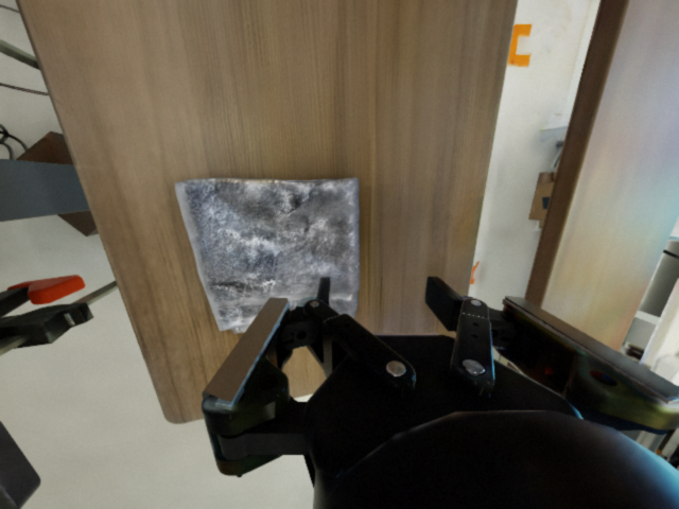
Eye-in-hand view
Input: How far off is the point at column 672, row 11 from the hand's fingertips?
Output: roughly 264 mm
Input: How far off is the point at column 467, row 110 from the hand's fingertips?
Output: roughly 248 mm
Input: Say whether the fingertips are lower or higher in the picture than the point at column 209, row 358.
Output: higher
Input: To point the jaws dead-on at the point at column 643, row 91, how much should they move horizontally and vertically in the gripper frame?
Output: right by 187 mm, up by 139 mm
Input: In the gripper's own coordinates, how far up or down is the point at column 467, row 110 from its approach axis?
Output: up by 162 mm
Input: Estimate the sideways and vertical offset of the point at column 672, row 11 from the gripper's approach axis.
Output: right by 188 mm, up by 184 mm
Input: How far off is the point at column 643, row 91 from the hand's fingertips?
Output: roughly 234 mm
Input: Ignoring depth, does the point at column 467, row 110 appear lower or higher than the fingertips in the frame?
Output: higher
